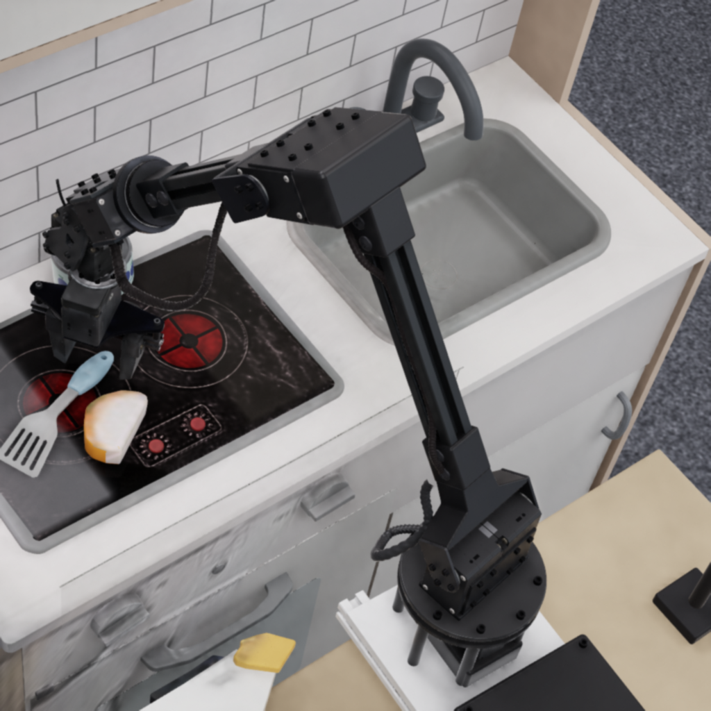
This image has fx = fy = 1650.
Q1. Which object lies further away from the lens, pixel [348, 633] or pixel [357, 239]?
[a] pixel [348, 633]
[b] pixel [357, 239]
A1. a

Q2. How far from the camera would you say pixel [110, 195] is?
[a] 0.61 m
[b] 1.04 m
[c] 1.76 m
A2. b

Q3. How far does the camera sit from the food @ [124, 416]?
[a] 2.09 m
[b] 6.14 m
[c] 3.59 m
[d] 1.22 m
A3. d

